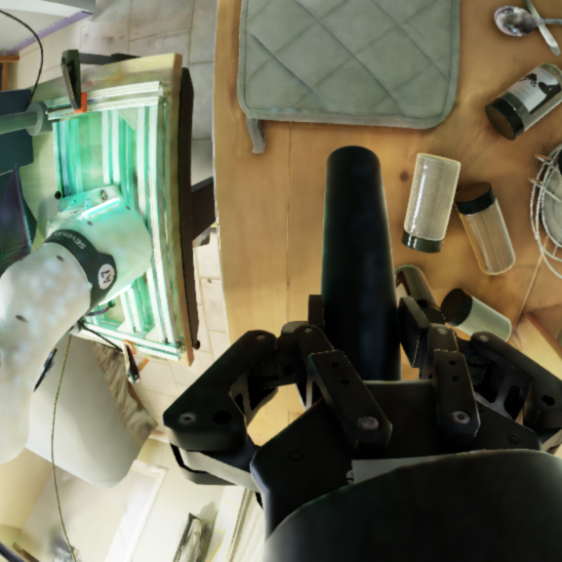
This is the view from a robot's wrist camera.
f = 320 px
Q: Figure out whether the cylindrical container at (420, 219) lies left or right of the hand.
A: right
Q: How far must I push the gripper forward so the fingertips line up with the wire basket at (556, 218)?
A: about 14.0 centimeters
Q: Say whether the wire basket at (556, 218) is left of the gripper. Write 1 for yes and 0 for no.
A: 0
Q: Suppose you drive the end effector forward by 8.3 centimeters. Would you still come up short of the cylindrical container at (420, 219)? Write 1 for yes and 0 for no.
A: 1
